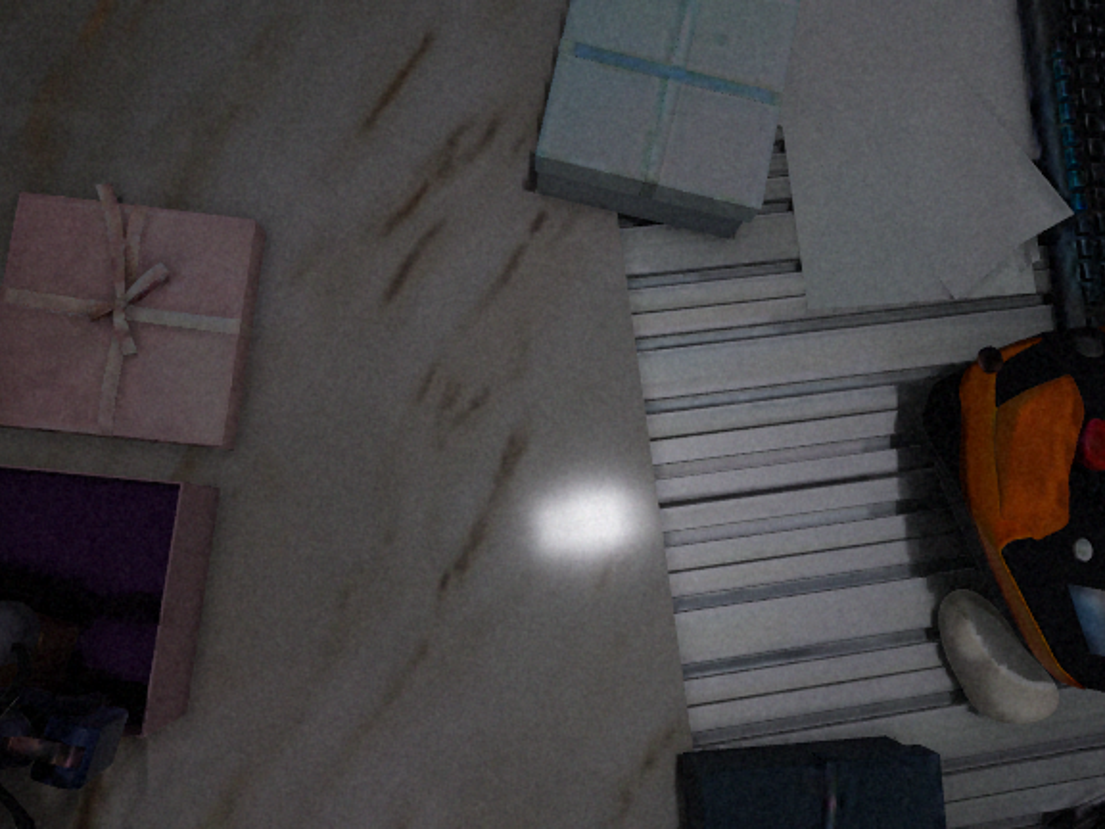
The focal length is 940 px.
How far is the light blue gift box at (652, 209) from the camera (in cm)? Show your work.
Physical size ≈ 14.1 cm
Edge pixels: (537, 182), (736, 230)
Apparent size = √((736 - 537)² + (230 - 182)²) = 205 px
Depth = focal length · physical size / apparent size = 940 · 14.1 / 205 = 64.7 cm
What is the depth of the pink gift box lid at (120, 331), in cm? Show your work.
Physical size ≈ 15.0 cm
Edge pixels: (105, 437), (139, 205)
Apparent size = √((139 - 105)² + (437 - 205)²) = 234 px
Depth = focal length · physical size / apparent size = 940 · 15.0 / 234 = 60.3 cm
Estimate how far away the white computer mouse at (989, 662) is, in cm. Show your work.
Physical size ≈ 4.8 cm
Edge pixels: (961, 684), (1018, 640)
Apparent size = √((1018 - 961)² + (684 - 640)²) = 72 px
Depth = focal length · physical size / apparent size = 940 · 4.8 / 72 = 62.7 cm
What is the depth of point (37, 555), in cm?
59.6
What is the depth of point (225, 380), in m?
0.598
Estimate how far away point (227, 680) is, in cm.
60.0
